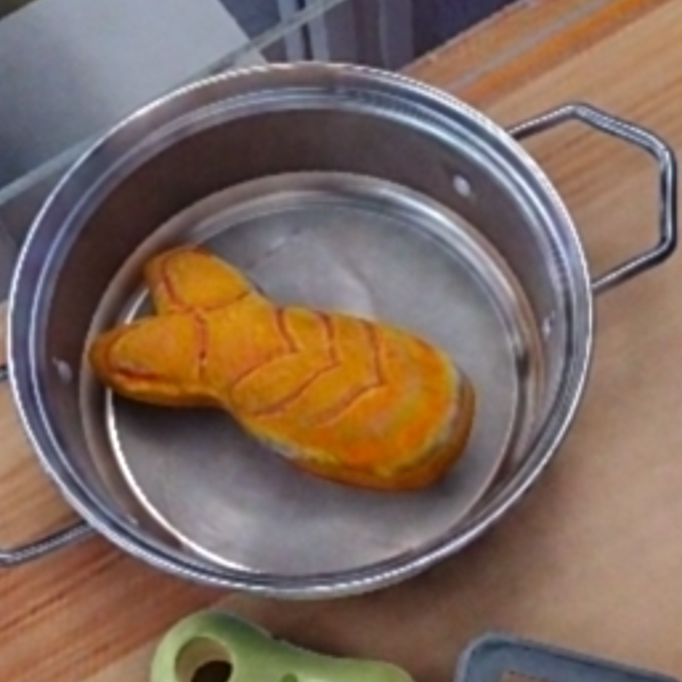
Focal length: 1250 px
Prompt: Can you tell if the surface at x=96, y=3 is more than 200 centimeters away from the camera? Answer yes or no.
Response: No.

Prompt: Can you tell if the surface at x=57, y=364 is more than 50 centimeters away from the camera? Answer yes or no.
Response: No.

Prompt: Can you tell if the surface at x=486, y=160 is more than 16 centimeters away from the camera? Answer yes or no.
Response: Yes.

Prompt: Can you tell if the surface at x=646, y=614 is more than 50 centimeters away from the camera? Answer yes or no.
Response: No.

